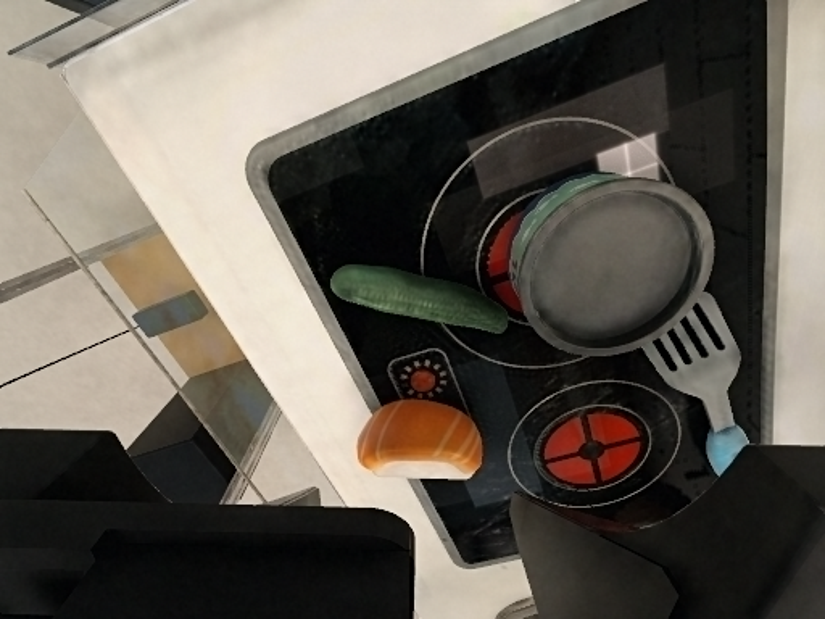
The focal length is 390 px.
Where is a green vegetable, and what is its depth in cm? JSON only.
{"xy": [348, 282], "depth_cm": 15.2}
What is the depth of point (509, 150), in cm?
14.5
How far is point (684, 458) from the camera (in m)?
0.212
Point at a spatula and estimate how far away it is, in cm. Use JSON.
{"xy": [714, 369], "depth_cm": 17.0}
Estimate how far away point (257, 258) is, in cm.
17.0
